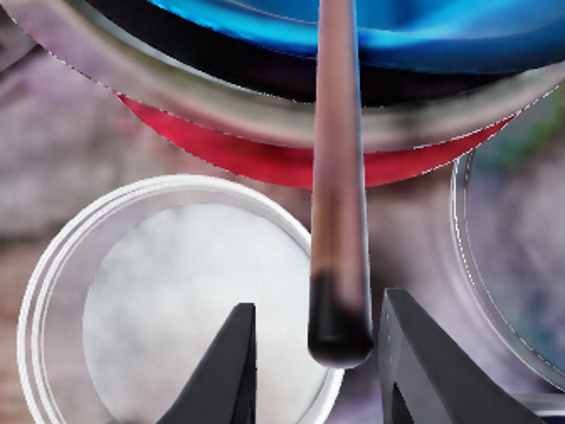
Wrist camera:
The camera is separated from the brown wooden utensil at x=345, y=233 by 5in.
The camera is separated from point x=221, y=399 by 3in.
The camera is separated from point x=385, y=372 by 4in.
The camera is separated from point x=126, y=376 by 9in.
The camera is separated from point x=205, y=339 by 9in.
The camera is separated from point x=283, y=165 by 10in.
